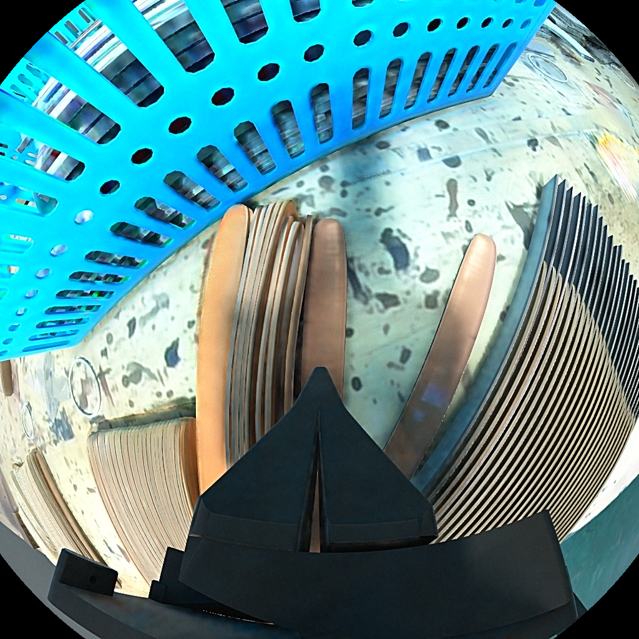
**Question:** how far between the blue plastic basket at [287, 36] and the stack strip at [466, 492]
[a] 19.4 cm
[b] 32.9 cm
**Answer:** a

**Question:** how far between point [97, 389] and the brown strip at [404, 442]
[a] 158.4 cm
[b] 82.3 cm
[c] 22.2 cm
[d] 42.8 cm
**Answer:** c

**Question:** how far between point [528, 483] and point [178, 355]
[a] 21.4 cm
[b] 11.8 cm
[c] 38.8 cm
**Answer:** a

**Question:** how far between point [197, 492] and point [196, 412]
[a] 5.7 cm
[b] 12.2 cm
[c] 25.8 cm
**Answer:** a

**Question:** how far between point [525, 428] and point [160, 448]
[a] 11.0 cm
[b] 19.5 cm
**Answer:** b

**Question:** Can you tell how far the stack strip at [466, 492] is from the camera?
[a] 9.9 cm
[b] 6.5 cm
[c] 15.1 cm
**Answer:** a

